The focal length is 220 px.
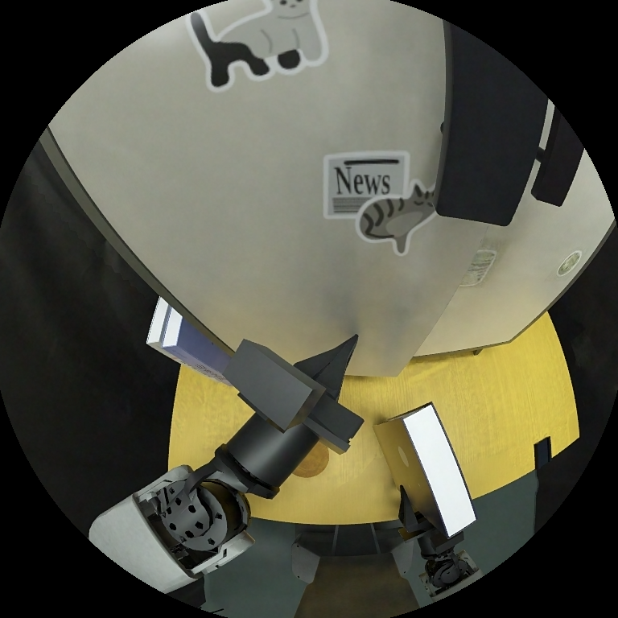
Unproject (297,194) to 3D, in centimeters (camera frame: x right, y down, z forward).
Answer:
(-0.6, -5.5, 9.5)

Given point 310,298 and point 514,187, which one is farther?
point 310,298

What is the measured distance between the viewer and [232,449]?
0.439ft

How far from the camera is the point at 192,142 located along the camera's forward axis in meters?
0.071

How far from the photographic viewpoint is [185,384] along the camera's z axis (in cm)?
52.9

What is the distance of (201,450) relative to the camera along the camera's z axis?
1.393 feet

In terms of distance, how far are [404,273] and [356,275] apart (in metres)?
0.032

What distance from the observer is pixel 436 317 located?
6.54 inches

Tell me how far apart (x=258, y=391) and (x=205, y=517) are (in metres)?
0.114

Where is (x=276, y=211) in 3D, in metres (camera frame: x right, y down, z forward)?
(-0.017, -0.050, 0.105)

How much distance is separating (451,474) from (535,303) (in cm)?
26.2

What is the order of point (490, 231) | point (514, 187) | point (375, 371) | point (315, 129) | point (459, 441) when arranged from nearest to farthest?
1. point (514, 187)
2. point (315, 129)
3. point (490, 231)
4. point (375, 371)
5. point (459, 441)

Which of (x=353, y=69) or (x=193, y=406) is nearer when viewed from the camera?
(x=353, y=69)

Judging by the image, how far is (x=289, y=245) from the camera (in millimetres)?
125

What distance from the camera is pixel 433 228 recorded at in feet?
0.318

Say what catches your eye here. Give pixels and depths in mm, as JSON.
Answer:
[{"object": "book", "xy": [425, 473], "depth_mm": 149}]

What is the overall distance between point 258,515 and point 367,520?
236 mm

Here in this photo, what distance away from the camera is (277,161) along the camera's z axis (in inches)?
3.18
